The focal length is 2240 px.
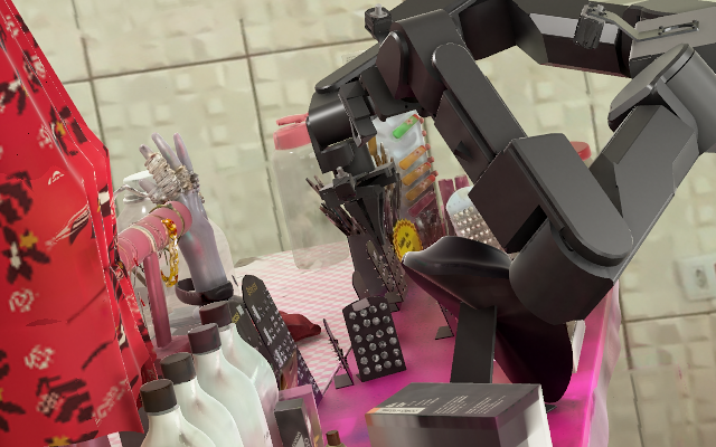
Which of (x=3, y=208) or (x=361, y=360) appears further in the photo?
(x=361, y=360)

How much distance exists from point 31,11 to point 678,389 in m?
1.469

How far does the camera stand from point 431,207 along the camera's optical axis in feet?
11.406

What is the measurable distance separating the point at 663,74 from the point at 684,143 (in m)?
0.097

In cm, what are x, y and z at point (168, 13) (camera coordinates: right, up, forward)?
(-36.9, 40.8, 437.0)

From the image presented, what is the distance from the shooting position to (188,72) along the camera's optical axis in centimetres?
439.2

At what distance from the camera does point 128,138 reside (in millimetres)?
4448

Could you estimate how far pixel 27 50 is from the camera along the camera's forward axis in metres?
2.241

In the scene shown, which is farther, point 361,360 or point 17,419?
point 361,360

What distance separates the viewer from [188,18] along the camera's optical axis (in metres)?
4.365

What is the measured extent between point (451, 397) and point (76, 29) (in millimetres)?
2165

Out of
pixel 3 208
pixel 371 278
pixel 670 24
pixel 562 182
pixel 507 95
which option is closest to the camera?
pixel 3 208

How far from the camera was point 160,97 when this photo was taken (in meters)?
4.415

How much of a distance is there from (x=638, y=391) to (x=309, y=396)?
6.793 feet

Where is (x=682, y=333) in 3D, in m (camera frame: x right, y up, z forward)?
(0.630, -0.214, 4.352)

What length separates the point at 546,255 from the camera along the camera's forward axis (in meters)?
2.303

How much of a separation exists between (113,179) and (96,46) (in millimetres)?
269

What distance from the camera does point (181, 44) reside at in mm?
4380

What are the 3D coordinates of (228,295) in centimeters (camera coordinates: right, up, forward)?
(-15.9, -8.9, 276.4)

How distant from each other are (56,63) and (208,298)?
1785 mm

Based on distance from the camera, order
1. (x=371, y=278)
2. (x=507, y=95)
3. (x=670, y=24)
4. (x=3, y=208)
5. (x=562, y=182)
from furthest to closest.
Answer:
(x=507, y=95) > (x=371, y=278) > (x=670, y=24) > (x=562, y=182) > (x=3, y=208)

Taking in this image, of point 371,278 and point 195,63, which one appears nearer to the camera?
point 371,278

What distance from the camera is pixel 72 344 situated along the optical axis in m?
2.182
